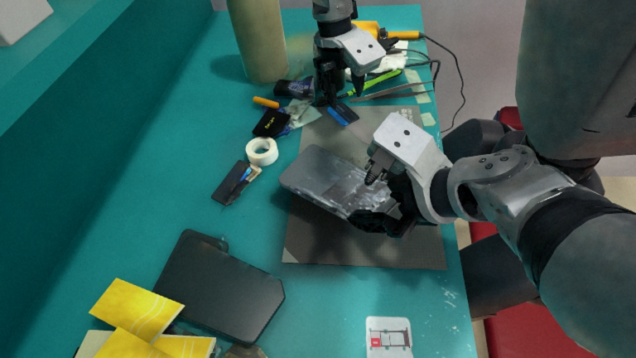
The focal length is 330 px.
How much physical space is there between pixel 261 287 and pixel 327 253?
95 mm

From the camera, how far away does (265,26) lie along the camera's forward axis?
0.59 m

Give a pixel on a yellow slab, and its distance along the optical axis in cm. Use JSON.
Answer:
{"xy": [143, 313], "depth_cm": 37.0}

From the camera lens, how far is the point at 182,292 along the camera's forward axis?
1.320ft

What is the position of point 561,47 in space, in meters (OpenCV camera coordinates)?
(0.210, -0.113, 0.284)

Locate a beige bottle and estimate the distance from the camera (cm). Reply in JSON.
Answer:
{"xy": [253, 45], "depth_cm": 61.5}

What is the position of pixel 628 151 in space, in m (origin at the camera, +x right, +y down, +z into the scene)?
(0.331, -0.030, 0.352)

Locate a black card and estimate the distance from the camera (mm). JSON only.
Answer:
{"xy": [275, 118], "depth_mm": 594}

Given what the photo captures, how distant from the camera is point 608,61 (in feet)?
0.82

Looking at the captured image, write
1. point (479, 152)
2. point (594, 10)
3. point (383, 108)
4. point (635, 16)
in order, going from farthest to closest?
1. point (383, 108)
2. point (479, 152)
3. point (594, 10)
4. point (635, 16)

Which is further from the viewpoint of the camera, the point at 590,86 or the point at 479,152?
the point at 479,152

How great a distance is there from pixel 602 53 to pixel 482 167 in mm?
120

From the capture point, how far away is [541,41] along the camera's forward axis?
0.32 m

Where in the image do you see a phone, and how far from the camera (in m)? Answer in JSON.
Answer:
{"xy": [246, 301], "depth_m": 0.390}

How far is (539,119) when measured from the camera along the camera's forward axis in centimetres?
36.0

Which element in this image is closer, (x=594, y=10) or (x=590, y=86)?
(x=594, y=10)

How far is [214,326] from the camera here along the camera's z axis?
37.5 centimetres

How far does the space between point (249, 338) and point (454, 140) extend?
0.47 meters

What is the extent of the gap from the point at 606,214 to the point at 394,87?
0.51 m

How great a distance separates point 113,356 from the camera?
34.0 cm

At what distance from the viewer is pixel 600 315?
127 mm
